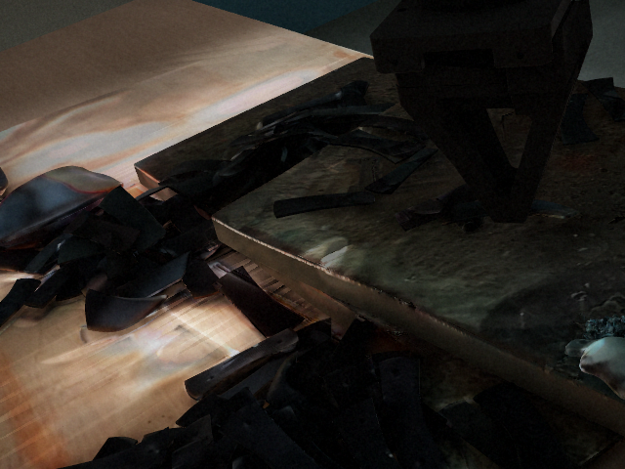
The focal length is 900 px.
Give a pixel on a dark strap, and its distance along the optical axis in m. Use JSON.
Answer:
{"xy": [367, 450], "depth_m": 0.346}

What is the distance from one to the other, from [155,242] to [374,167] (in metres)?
0.14

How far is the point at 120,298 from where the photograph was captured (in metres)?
0.49

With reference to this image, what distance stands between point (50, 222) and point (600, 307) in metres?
0.37

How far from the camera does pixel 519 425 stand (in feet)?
1.13

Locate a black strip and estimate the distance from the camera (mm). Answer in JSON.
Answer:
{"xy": [192, 187], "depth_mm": 559}

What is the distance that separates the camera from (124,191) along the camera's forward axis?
569 mm

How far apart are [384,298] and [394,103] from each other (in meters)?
0.25

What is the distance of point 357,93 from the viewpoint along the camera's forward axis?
64.1cm

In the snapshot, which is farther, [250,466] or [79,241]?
[79,241]

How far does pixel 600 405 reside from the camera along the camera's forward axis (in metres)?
0.33

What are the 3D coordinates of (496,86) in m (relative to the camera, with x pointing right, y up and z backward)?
(0.069, 0.055, -0.336)

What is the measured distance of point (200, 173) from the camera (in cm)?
58.6

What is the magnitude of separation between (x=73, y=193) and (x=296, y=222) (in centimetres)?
20.8

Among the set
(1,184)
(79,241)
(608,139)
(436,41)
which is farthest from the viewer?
(1,184)

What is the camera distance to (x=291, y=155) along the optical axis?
22.14 inches

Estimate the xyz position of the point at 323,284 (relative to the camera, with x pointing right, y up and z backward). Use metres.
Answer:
(0.006, -0.025, -0.449)

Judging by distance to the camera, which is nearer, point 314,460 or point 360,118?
point 314,460

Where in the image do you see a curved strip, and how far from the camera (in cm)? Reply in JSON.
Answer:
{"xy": [464, 213], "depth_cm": 40.1}

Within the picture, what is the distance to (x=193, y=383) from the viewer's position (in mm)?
439
